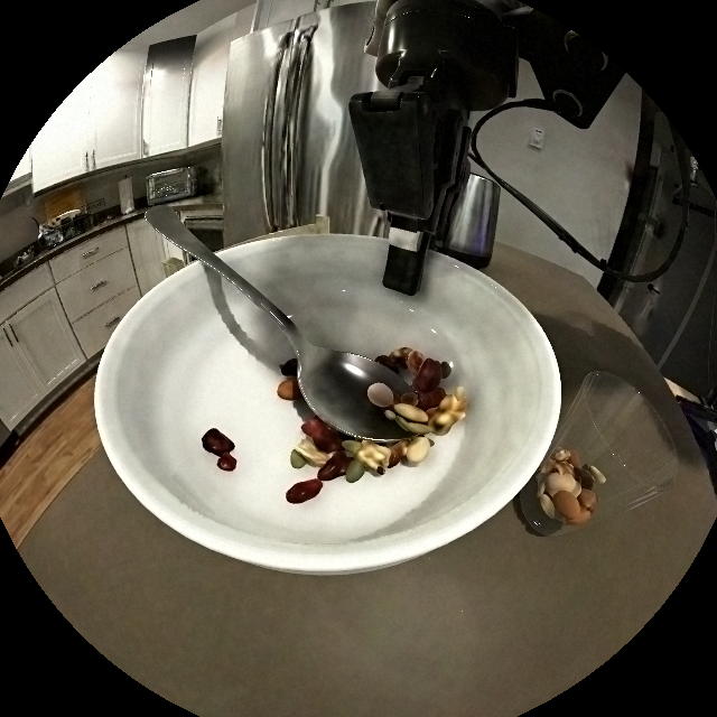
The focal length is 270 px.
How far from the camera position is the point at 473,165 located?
3.644 feet

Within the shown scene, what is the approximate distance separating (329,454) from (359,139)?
12.8 cm

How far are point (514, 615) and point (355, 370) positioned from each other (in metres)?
0.162

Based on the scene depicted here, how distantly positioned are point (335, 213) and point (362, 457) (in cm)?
91.2

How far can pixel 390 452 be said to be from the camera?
0.100 meters

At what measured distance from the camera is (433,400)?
0.120 metres

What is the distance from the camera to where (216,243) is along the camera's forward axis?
4.329 feet

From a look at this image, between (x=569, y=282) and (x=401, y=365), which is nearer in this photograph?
(x=401, y=365)

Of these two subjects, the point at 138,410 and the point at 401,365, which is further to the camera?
the point at 401,365

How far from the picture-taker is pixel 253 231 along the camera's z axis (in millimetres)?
1027

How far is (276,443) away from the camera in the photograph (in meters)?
0.108

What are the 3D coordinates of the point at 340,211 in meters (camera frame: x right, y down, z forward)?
(-0.063, -0.499, 0.821)

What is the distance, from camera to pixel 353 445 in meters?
0.104

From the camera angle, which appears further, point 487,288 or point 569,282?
point 569,282

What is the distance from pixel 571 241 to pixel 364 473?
9.75 inches

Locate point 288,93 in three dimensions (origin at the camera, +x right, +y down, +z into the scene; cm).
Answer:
(-25.0, -94.7, 60.8)

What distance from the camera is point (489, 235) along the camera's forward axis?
1.414ft

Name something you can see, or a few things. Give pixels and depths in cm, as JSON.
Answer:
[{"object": "drawer", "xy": [96, 249], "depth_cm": 102.8}, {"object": "clear cup", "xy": [610, 419], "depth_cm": 11.0}, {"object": "silver spoon", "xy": [327, 391], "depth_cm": 12.2}]
